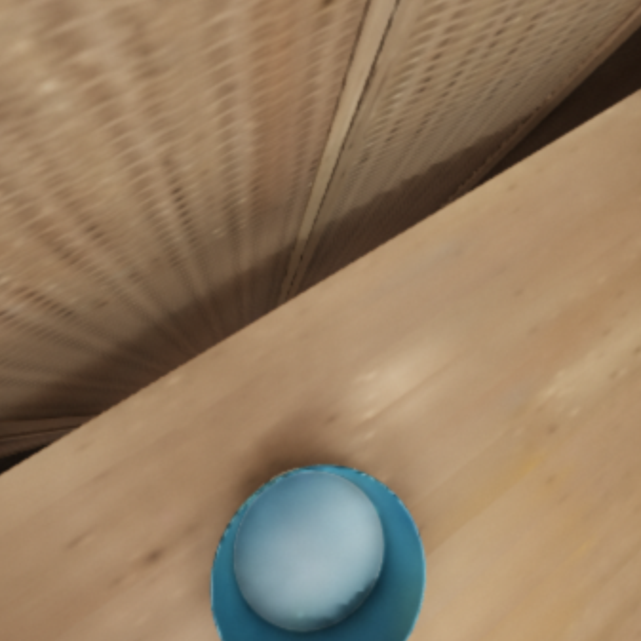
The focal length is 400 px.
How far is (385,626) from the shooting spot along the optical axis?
0.210 m

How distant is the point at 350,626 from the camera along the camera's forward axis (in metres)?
0.223

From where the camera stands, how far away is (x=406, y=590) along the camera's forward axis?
21.3cm

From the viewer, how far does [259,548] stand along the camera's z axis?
23.1 cm

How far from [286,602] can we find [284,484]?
71mm

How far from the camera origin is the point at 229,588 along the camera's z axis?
0.684 ft

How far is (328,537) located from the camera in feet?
0.787

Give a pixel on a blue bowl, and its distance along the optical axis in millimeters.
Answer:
(291, 596), 228 millimeters

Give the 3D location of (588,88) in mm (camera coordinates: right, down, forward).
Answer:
(369, -305, 584)

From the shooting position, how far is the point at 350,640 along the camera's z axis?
0.213 m

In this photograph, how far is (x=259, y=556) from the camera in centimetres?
23.0

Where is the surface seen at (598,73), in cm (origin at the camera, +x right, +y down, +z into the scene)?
(35.8, -30.5, 54.9)
